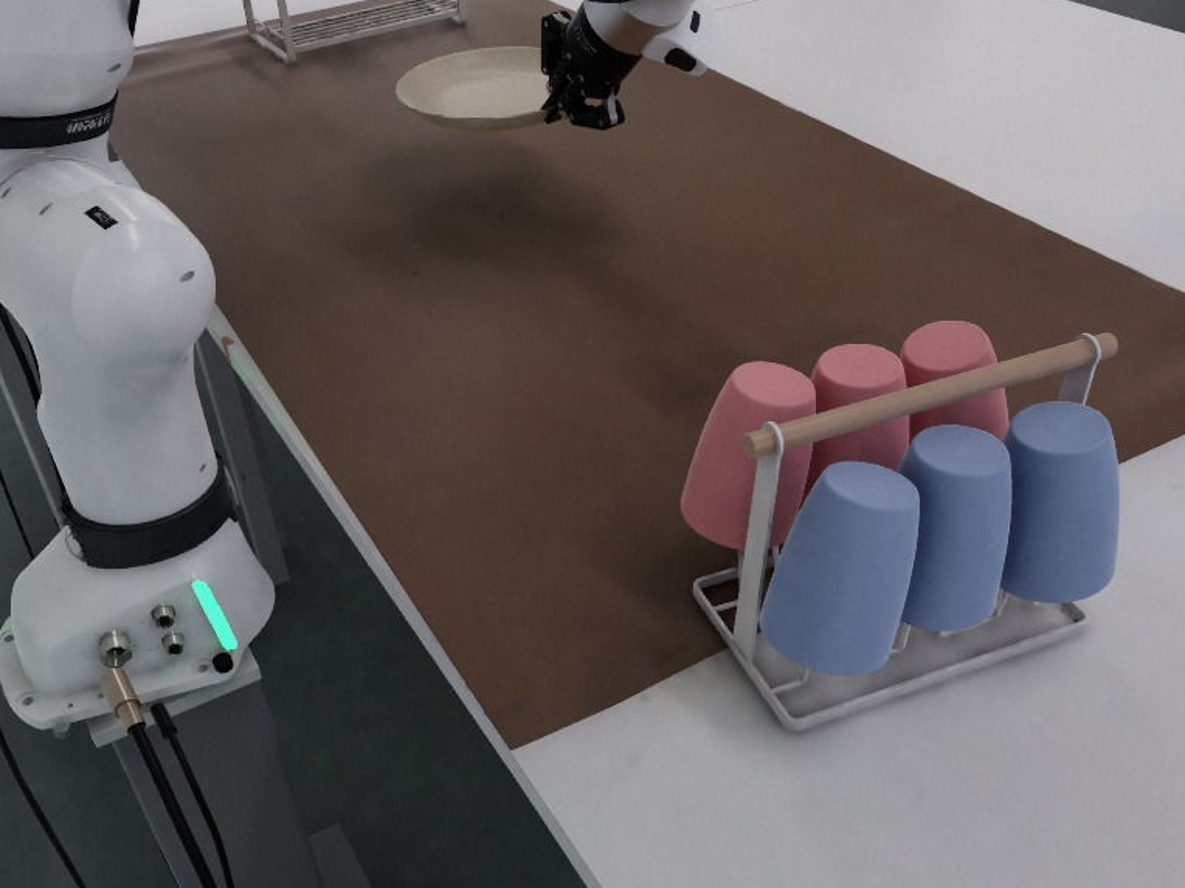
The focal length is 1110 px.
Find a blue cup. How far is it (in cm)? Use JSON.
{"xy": [821, 600], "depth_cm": 61.0}
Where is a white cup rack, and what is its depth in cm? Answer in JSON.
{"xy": [835, 423], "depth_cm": 61.7}
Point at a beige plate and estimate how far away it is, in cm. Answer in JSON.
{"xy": [495, 106], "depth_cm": 124.6}
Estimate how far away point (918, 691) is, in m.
0.698
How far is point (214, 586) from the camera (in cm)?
85.0
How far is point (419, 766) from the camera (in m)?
1.597
